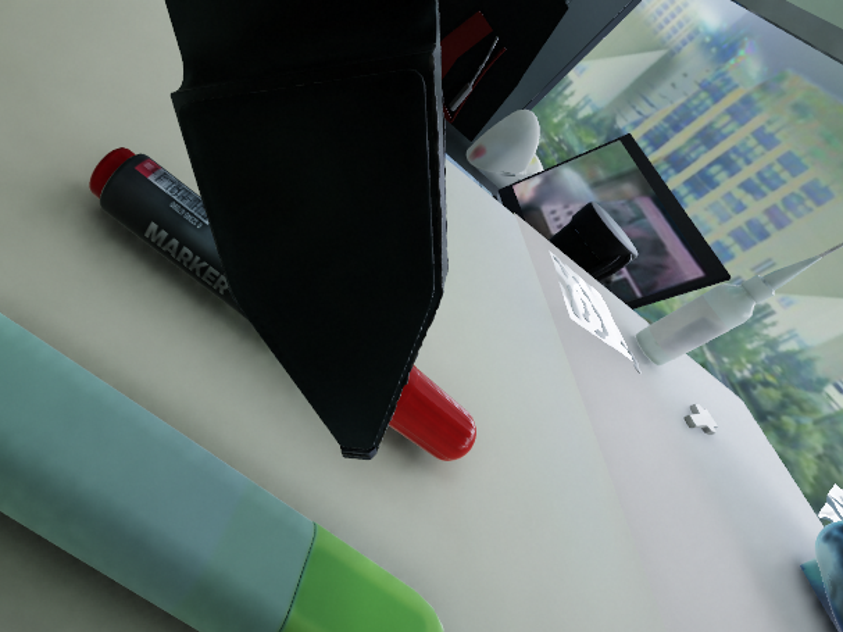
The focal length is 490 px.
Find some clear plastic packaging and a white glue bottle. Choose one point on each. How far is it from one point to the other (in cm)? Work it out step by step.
Clear plastic packaging: pixel (572, 288), depth ≈ 37.4 cm
White glue bottle: pixel (663, 339), depth ≈ 38.7 cm
Offset across the image ≈ 8.7 cm
Depth offset = 38.7 - 37.4 = 1.3 cm
Straight-line distance = sqrt(offset across the image^2 + depth offset^2) = sqrt(8.7^2 + 1.3^2) = 8.8 cm
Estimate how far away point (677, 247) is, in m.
0.649
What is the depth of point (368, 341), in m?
0.062
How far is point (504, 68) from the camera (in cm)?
109.8
